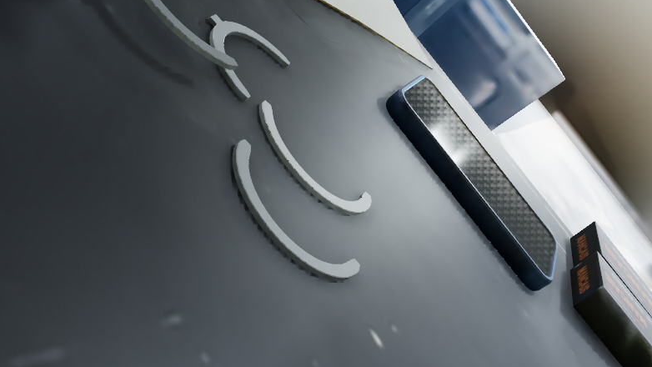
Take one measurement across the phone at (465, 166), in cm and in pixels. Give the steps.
Actual size ≈ 15.9 cm
Opposite edges: (401, 86), (553, 278)
Size in the image = √((553 - 401)² + (278 - 86)²) = 245 px
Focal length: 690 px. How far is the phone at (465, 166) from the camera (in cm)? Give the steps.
Depth = focal length · actual size / size in the image = 690 · 15.9 / 245 = 44.8 cm
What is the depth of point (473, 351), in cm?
33.1
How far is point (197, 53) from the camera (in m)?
0.295
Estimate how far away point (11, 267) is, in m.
0.164
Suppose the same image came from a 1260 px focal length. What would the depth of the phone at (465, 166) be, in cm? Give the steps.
Depth = focal length · actual size / size in the image = 1260 · 15.9 / 245 = 81.8 cm
